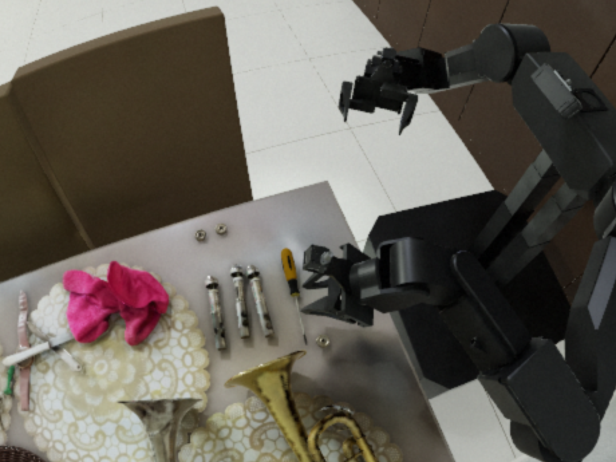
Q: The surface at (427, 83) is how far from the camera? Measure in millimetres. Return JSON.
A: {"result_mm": 996}
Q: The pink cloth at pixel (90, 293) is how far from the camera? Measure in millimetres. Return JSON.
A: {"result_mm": 646}
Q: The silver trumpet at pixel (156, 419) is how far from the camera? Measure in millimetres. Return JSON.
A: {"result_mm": 500}
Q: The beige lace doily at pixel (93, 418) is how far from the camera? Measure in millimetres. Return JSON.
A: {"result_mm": 567}
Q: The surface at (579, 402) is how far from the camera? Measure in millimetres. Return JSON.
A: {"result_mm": 421}
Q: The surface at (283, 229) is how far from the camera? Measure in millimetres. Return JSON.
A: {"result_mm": 750}
